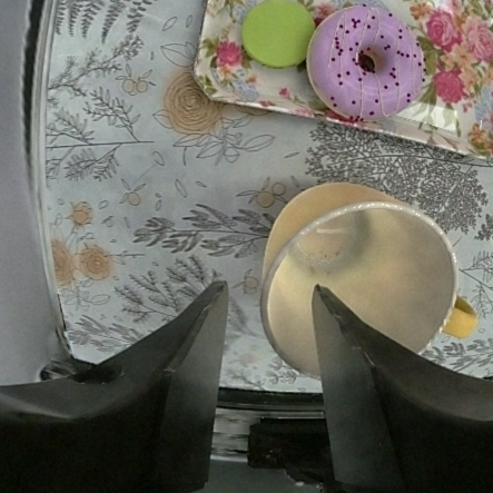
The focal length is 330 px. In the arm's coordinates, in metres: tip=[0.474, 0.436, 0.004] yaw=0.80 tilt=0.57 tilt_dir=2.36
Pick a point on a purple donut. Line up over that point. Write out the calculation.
Purple donut: pixel (351, 35)
Where the gripper would land: (269, 237)
Error right in the image ≈ 0.045 m
Error up in the image ≈ 0.110 m
Image right, in the arm's axes = (cos(yaw), sin(yaw)) = (cos(0.80), sin(0.80)) = (0.697, 0.717)
Image up, in the arm's axes = (-sin(yaw), cos(yaw)) = (-0.717, 0.697)
Move = error right * image right + error up * image up = 0.045 * (0.697, 0.717) + 0.110 * (-0.717, 0.697) = (-0.048, 0.109) m
New position = tip + move = (0.474, 0.436) + (-0.048, 0.109) = (0.426, 0.545) m
Length of the move = sqrt((-0.048)^2 + 0.109^2) = 0.119 m
Lined up to begin with (within 0.02 m)? 0.119 >= 0.02, so no
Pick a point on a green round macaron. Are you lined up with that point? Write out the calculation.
Green round macaron: pixel (277, 25)
Where the gripper would land: (269, 237)
Error right in the image ≈ 0.006 m
Error up in the image ≈ 0.122 m
Image right, in the arm's axes = (cos(yaw), sin(yaw)) = (cos(0.80), sin(0.80)) = (0.697, 0.717)
Image up, in the arm's axes = (-sin(yaw), cos(yaw)) = (-0.717, 0.697)
Move = error right * image right + error up * image up = 0.006 * (0.697, 0.717) + 0.122 * (-0.717, 0.697) = (-0.083, 0.089) m
New position = tip + move = (0.474, 0.436) + (-0.083, 0.089) = (0.391, 0.525) m
Length of the move = sqrt((-0.083)^2 + 0.089^2) = 0.122 m
Lined up (within 0.02 m)? 0.122 >= 0.02, so no
